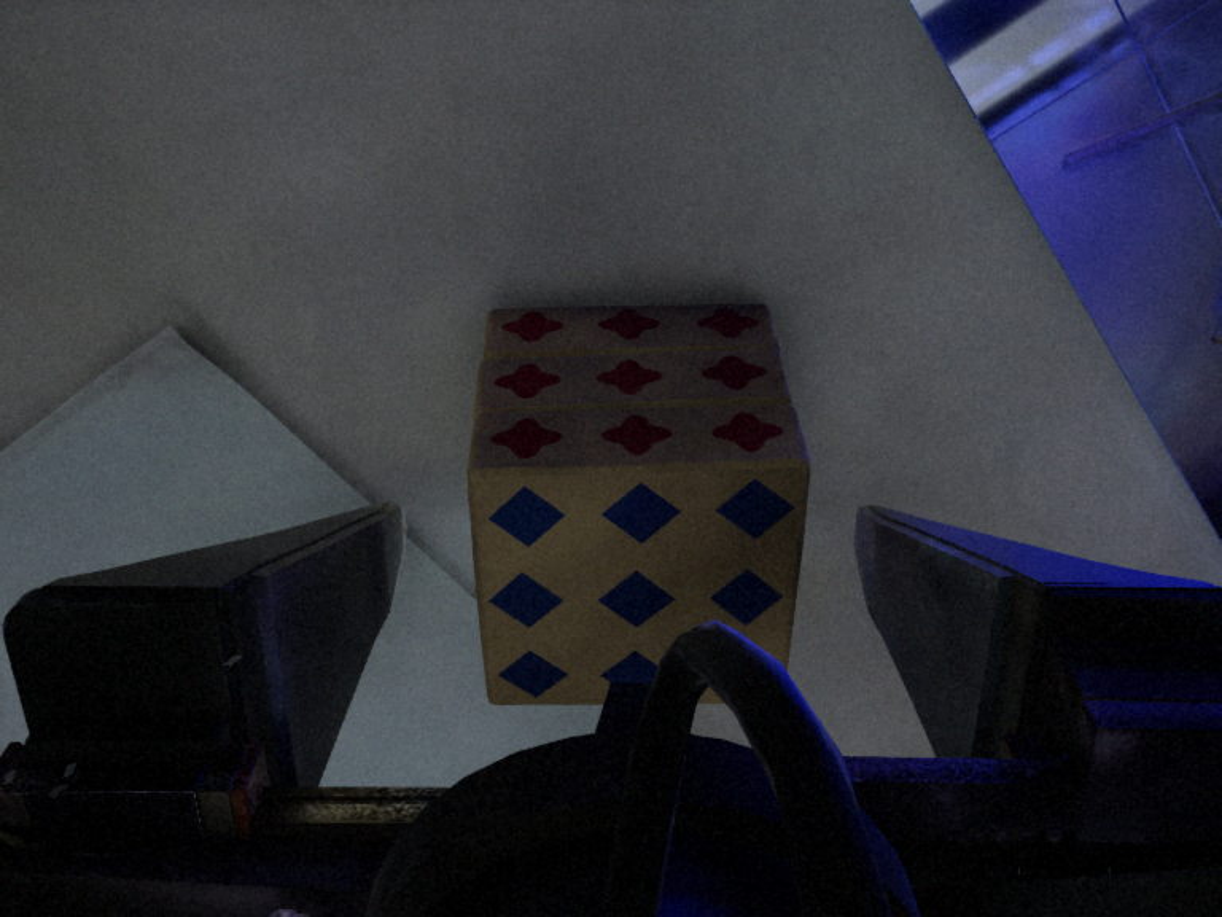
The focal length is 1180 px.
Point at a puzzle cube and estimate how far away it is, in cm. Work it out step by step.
Pixel: (591, 538)
Edge pixels: (469, 507), (806, 502)
Apparent size = sqrt((806 - 469)^2 + (507 - 502)^2) = 337 px
Actual size ≈ 5.7 cm
Depth = focal length * actual size / apparent size = 1180 * 5.7 / 337 = 20.0 cm
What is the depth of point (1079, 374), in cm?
25.1
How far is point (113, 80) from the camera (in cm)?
21.4
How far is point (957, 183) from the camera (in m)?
0.226
